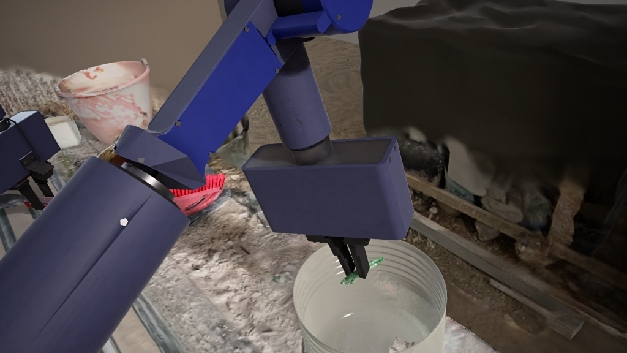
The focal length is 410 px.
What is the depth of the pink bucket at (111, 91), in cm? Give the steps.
Actual size ~ 19.8 cm
Opposite edges: (77, 116), (149, 83)
Apparent size = sqrt((149 - 77)**2 + (116 - 83)**2) = 79 px
Distance from the camera = focal length * actual size / apparent size = 410 * 19.8 / 79 = 102.8 cm
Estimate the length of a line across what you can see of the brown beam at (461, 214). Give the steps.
Actual size ~ 10.4 cm
Opposite edges: (457, 223), (468, 201)
Apparent size = sqrt((468 - 457)**2 + (223 - 201)**2) = 25 px
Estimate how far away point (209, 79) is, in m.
0.239
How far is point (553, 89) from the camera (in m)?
1.284
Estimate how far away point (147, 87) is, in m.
1.124
